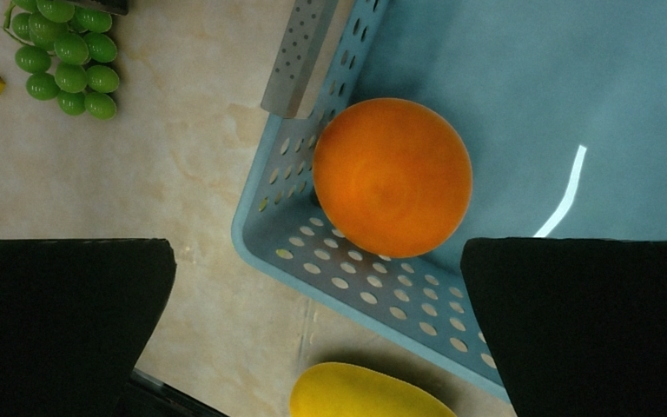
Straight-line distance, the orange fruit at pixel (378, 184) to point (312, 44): 65 millimeters.
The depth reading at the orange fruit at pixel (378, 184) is 168 millimeters.
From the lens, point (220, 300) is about 290 millimeters away.
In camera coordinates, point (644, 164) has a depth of 191 millimeters.
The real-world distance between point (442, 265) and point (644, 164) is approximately 117 millimeters.
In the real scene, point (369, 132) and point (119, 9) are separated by 186 millimeters, point to point.
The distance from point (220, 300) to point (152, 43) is 192 millimeters.
